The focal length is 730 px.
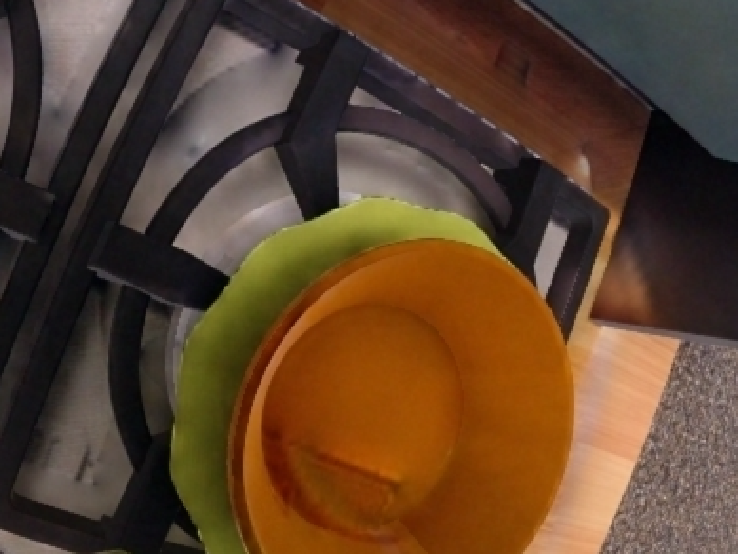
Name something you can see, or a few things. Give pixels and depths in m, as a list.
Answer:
- orange container [381,469]: 0.162 m

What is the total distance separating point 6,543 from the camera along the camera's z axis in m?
0.149

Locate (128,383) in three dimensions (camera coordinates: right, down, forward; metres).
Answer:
(-0.050, 0.023, 0.147)

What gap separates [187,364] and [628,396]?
18.1 cm

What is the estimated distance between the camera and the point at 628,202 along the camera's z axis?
9.68 inches

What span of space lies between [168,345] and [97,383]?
0.019 metres

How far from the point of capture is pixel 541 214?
0.617 ft

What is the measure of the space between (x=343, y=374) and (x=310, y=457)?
1.9 cm

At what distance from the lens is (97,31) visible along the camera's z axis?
0.489 feet

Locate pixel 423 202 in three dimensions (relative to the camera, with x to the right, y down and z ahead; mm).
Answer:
(14, -20, 193)

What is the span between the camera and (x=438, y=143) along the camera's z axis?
0.177 meters

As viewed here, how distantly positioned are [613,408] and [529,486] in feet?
0.358

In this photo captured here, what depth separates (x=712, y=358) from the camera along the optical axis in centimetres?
113.5

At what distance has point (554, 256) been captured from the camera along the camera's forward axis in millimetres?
217

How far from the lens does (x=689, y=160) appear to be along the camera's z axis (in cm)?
22.8
